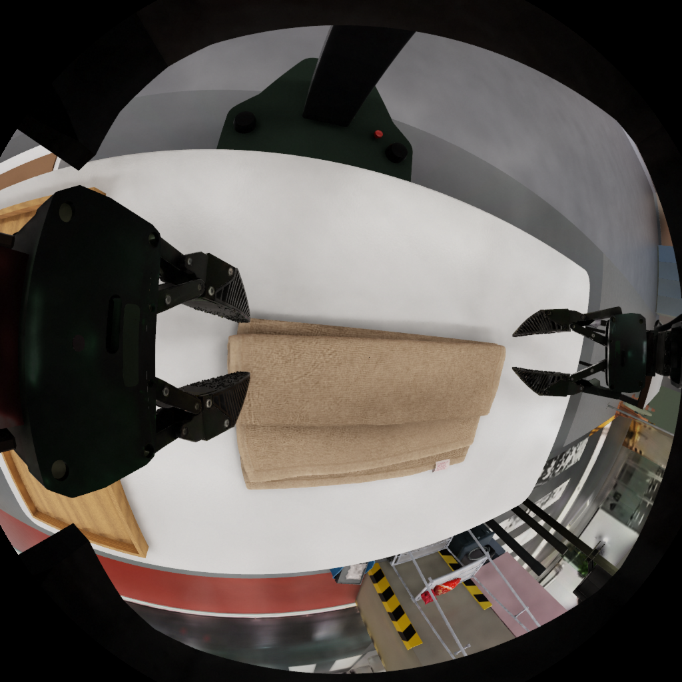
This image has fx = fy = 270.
[request] dist the brown towel at [353, 388] to the rack at [446, 577], in inches? Leave out the unit.
[reply] 72.4
[request] Tell me the distance from the camera to the brown towel at [353, 388]. Measure in inches. Leave out the unit.
[reply] 10.2
[request] How distant is the wooden tray wall at [141, 551] from point [301, 67], in inches? Leave out the unit.
[reply] 50.1
[request] how far away is the rack at [446, 577] from the camera in this shot
Measure in inches. Leave out the unit.
[reply] 45.0
[request] Would you say the wooden tray wall at [141, 551] sits under 6 inches away from the camera?
[reply] No
[request] quick check: point [338, 140] or point [274, 429] closer to cam?
[reply] point [274, 429]
[request] Which has the larger distance to the camera, point [467, 438] or point [301, 67]?
[reply] point [301, 67]
